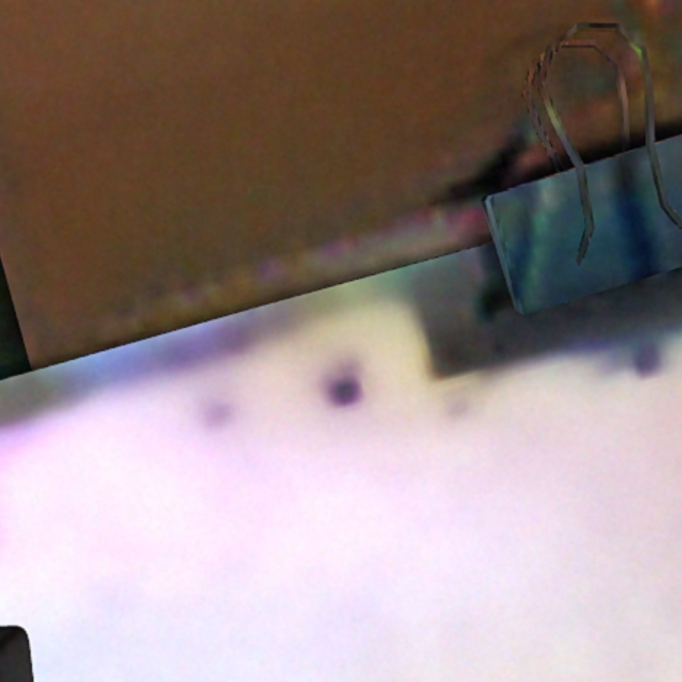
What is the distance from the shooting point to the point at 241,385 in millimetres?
173

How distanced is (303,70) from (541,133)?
39mm

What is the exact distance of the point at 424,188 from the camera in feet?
0.566

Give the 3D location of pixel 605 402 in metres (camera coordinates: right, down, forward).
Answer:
(0.043, 0.010, 0.172)

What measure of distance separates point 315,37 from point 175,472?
2.94 inches

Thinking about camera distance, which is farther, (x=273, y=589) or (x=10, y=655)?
(x=273, y=589)

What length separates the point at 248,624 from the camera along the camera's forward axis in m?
0.178

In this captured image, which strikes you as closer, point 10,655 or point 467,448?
point 10,655

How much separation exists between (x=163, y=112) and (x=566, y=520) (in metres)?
0.094

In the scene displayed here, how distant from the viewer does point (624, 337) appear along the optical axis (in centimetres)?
17.0

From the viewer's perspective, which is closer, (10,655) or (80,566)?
(10,655)

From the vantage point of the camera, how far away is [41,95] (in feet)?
0.567

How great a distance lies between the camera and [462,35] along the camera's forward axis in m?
0.169

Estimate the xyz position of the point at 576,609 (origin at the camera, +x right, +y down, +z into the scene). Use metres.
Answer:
(0.040, 0.045, 0.176)

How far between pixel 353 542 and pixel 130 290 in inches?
2.22

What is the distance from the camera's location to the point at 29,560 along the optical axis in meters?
0.178

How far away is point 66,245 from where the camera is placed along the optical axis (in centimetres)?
17.6

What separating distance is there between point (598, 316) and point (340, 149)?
0.050m

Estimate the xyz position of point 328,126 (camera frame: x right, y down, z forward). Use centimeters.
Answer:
(-0.2, -3.5, 17.2)

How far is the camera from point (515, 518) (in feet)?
0.572

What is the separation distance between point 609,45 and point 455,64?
2.5 cm
